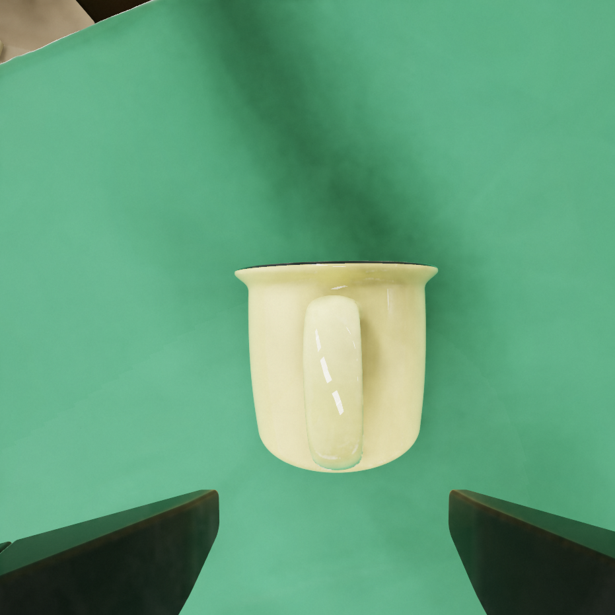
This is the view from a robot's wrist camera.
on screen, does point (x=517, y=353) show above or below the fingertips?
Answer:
Above
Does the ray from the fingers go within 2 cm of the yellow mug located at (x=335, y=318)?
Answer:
Nope
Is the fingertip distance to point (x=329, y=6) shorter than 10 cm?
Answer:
Nope
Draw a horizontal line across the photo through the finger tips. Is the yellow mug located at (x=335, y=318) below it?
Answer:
Nope
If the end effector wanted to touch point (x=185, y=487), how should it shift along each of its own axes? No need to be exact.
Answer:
Left: 11 cm; down: 7 cm; forward: 13 cm
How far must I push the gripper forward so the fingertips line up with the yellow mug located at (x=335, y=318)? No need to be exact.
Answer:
~1 cm
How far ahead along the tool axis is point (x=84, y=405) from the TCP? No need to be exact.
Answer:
~13 cm
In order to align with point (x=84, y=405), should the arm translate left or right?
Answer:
Left
